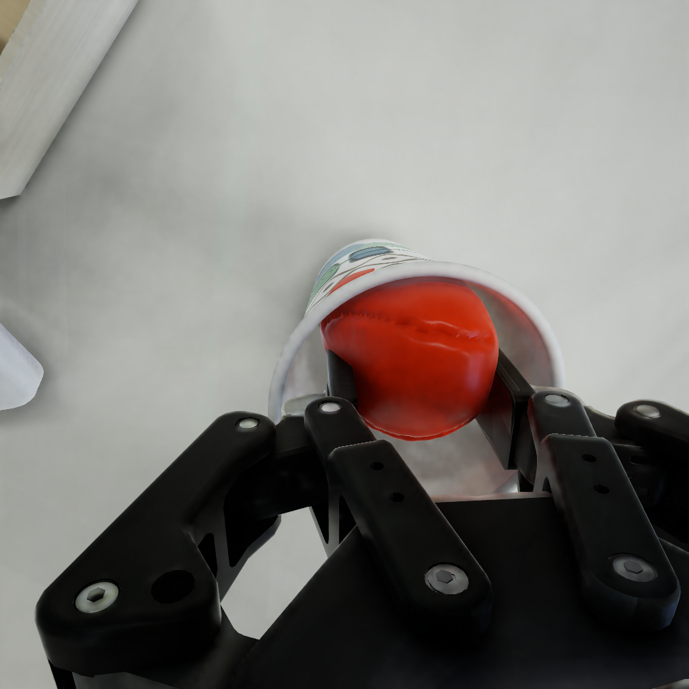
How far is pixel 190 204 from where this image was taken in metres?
0.25

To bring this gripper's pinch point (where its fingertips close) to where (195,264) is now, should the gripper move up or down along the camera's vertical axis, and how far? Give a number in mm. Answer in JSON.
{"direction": "up", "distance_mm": 46}

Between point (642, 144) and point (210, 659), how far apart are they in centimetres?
27.0

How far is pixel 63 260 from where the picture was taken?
0.826 ft

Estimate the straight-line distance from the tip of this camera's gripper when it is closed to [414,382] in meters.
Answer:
0.04

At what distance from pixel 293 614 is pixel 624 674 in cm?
4.2

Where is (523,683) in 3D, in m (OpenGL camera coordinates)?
(0.021, -0.040, -0.065)

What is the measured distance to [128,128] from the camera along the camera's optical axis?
0.23m

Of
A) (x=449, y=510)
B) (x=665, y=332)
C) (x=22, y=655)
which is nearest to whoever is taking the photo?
(x=449, y=510)

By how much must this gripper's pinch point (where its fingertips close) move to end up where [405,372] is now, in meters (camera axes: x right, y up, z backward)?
(-0.005, 0.002, 0.037)

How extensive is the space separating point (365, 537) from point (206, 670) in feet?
0.09

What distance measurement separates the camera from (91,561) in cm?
8.1

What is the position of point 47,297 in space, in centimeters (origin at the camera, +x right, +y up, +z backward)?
(-14.0, 2.2, -25.7)

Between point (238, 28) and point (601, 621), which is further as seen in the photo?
point (238, 28)

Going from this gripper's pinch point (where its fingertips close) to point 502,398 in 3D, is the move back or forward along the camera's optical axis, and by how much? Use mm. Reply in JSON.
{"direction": "back", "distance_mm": 28}

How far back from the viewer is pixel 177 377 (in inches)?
10.90

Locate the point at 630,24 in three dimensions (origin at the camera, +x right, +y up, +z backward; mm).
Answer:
(121, 135, -232)

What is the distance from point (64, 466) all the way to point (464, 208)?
24.4cm

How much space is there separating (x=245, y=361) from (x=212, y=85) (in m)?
0.13

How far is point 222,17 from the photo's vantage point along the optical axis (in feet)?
0.72

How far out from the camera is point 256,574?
0.33 metres

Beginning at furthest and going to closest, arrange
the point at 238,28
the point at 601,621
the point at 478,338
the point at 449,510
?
the point at 238,28 → the point at 478,338 → the point at 449,510 → the point at 601,621

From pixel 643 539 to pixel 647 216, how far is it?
22.9cm

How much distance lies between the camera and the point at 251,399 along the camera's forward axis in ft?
0.93

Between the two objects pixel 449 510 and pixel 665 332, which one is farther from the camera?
pixel 665 332

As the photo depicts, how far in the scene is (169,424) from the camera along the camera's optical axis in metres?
0.29

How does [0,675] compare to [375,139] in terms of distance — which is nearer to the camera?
[375,139]
